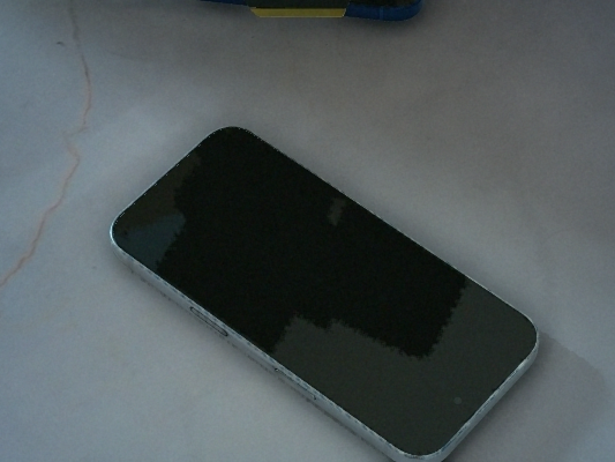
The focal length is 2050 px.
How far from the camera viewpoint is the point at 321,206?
73.1 centimetres

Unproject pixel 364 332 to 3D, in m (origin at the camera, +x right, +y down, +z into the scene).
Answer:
(0.019, 0.034, 0.700)

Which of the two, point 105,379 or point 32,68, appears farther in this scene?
point 32,68

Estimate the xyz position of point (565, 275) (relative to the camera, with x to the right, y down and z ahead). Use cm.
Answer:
(9.1, 1.6, 72.5)

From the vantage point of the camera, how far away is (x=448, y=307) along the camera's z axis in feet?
2.316

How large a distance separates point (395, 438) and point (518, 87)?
0.546ft

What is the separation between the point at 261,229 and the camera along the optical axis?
725mm

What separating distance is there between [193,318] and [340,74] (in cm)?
12.3

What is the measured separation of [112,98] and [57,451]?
0.500 feet

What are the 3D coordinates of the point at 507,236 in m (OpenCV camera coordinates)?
(0.072, 0.002, 0.735)

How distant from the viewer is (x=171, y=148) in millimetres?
757

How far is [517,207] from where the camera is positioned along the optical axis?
2.436ft

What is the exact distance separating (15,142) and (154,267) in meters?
0.083

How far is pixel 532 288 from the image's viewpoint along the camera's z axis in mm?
722

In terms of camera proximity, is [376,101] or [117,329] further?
[376,101]

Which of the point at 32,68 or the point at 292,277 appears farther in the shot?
the point at 32,68

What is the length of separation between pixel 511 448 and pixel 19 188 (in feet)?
0.669

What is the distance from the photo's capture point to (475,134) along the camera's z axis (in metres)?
0.762

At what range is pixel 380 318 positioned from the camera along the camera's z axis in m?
0.703

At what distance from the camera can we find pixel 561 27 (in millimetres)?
794

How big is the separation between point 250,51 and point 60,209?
0.102 meters
